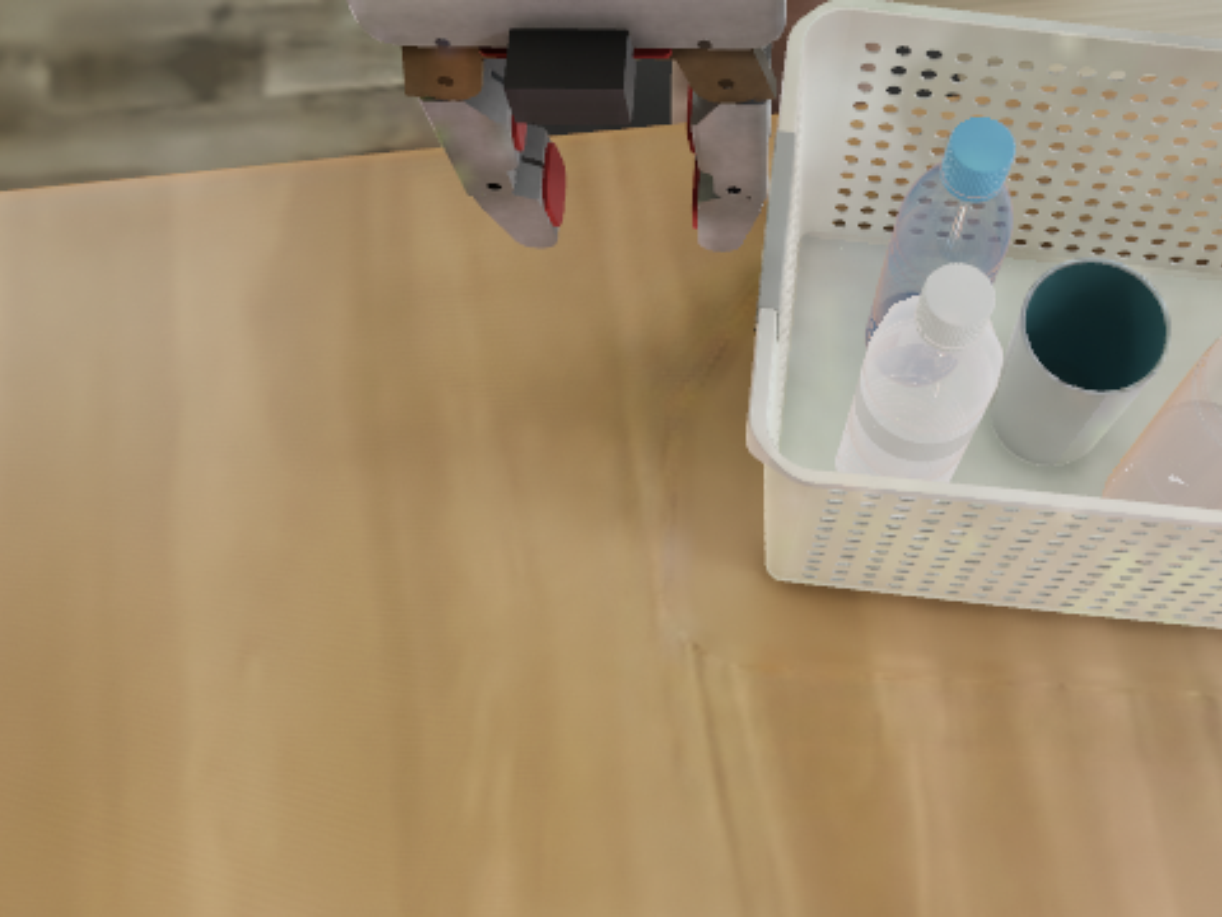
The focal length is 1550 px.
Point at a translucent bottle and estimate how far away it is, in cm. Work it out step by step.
Position in the image: (925, 426)
Edge pixels: (858, 377), (982, 415)
Span in the image = √((982 - 858)² + (415 - 377)²) = 130 px
Real span ≈ 6.4 cm
Distance = focal length · real span / span in the image = 1550 · 6.4 / 130 = 76.3 cm
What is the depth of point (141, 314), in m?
0.917
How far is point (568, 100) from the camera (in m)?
0.518
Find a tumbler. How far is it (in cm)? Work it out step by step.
Position in the image: (1042, 390)
Edge pixels: (1018, 315), (1127, 406)
Span in the image = √((1127 - 1018)² + (406 - 315)²) = 142 px
Real span ≈ 7.6 cm
Distance = focal length · real span / span in the image = 1550 · 7.6 / 142 = 83.0 cm
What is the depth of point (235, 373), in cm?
90.6
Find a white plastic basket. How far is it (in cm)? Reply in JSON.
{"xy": [826, 273], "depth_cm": 94.0}
